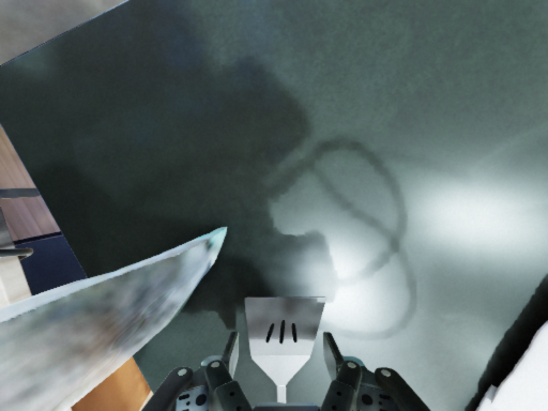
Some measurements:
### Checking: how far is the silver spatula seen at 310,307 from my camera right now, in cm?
13.8cm

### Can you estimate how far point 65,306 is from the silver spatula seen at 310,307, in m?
0.120m

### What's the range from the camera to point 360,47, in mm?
163mm

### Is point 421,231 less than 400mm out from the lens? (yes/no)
yes

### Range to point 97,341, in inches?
3.5in

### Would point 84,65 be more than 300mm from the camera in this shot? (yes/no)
no

